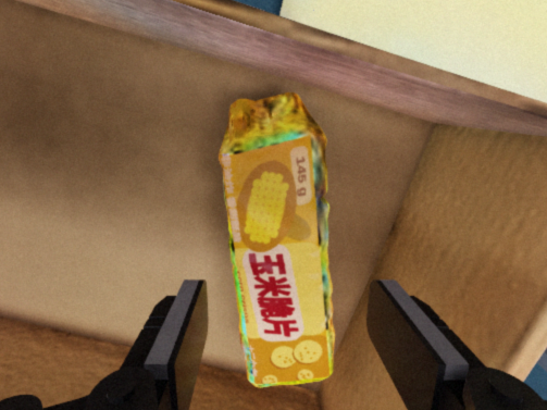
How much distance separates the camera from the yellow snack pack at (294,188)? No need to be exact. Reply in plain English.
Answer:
16 centimetres from the camera.
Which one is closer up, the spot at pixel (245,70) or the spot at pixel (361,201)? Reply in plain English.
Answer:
The spot at pixel (245,70), by the look of it.
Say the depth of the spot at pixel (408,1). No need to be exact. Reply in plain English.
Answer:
17 centimetres.
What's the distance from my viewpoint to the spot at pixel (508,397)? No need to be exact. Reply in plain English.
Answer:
Roughly 6 centimetres.
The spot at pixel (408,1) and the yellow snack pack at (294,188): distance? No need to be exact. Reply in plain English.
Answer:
I get 13 centimetres.
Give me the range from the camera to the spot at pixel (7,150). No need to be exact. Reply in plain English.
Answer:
Around 19 centimetres.
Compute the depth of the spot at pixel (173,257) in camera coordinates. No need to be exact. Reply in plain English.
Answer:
Looks like 22 centimetres.
